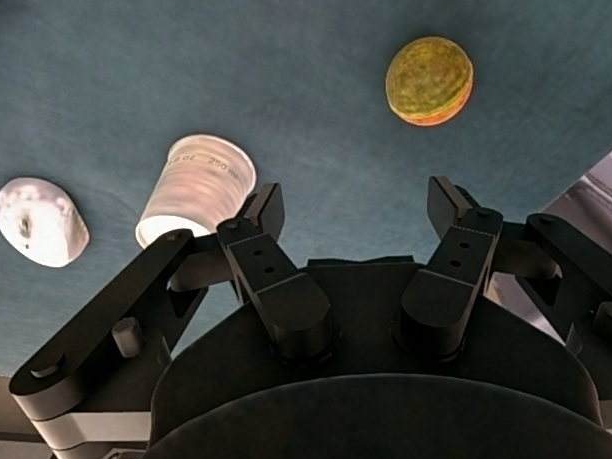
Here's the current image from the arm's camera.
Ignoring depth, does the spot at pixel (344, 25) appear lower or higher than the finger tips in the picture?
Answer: Higher
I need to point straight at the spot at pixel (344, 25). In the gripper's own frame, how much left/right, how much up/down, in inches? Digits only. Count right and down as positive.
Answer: [-0.2, -3.2]
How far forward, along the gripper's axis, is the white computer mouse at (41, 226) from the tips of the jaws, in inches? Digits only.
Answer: 3.9
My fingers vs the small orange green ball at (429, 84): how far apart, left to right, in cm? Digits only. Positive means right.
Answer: 4.2
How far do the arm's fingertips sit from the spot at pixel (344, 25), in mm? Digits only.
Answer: 119
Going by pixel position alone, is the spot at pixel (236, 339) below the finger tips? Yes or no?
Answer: Yes
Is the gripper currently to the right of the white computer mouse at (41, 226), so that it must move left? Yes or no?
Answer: Yes
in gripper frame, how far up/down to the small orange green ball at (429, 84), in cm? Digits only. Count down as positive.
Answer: -4.9
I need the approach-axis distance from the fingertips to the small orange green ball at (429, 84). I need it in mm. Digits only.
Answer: 43
